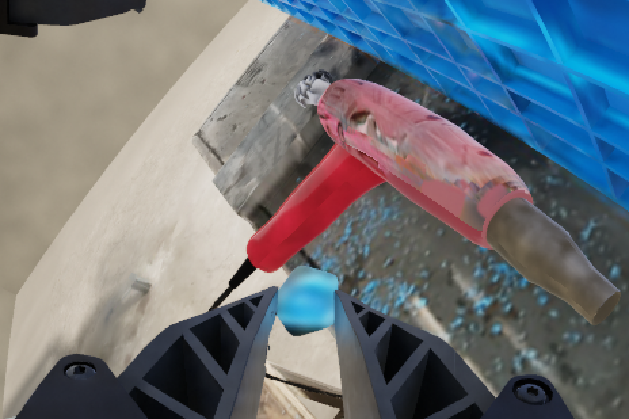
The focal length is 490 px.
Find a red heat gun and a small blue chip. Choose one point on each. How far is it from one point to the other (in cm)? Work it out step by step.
Red heat gun: pixel (374, 122), depth ~ 34.4 cm
Small blue chip: pixel (302, 308), depth ~ 11.7 cm
Offset across the image ~ 9.5 cm
Depth offset = 34.4 - 11.7 = 22.7 cm
Straight-line distance = sqrt(offset across the image**2 + depth offset**2) = sqrt(9.5**2 + 22.7**2) = 24.6 cm
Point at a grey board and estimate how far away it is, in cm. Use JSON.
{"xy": [273, 151], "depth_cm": 51.9}
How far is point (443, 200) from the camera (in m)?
0.28
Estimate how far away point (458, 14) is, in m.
0.22
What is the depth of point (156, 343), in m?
0.08
